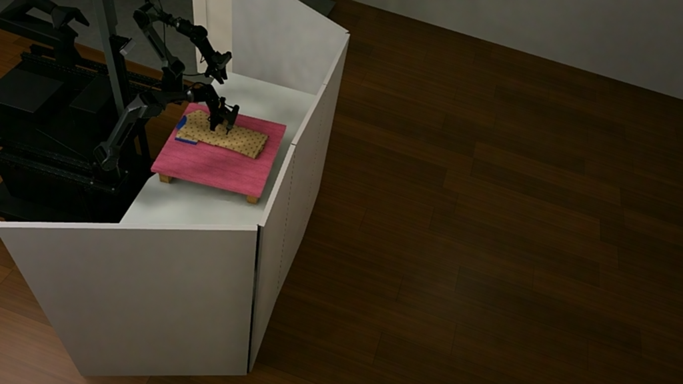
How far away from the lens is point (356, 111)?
3915 millimetres

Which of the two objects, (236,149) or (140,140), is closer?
(236,149)

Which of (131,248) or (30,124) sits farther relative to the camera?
(30,124)

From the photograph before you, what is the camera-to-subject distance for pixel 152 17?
2.249m

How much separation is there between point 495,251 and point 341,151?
121.6 cm

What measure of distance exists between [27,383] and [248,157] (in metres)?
1.424

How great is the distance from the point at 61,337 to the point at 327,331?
124.1cm

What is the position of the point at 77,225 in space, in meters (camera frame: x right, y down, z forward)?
(-0.799, 0.102, 1.589)

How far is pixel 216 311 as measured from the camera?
80.45 inches

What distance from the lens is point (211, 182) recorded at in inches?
86.21

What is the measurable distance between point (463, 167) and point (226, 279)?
2280 mm

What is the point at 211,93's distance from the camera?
2.149 m

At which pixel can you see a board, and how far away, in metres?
[239,170], 2.256 metres

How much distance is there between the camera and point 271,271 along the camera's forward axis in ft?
7.394

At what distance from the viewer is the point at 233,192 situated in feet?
7.544

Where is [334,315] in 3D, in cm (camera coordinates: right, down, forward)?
(-3.8, 65.9, 281.1)

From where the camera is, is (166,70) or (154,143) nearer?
(166,70)

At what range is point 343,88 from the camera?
13.354 ft
